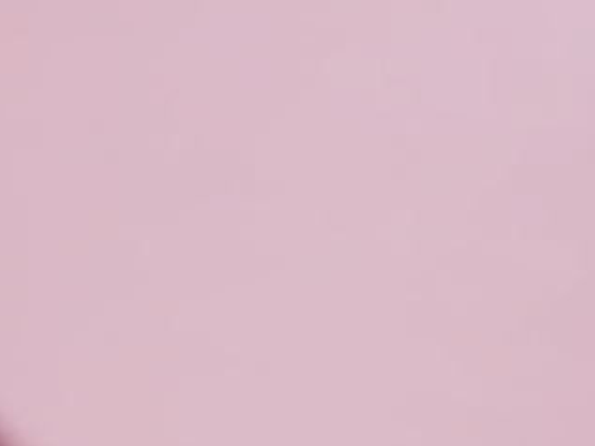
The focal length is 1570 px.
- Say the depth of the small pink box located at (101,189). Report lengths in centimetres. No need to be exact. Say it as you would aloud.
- Ten centimetres
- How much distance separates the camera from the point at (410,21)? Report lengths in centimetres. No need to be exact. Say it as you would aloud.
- Nine centimetres
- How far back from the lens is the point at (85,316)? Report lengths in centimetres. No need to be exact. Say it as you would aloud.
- Ten centimetres
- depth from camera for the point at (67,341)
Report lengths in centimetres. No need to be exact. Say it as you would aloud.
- Ten centimetres
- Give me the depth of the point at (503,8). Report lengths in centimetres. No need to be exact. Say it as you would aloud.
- Nine centimetres
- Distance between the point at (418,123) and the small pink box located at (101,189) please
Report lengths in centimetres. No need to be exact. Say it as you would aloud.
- Two centimetres
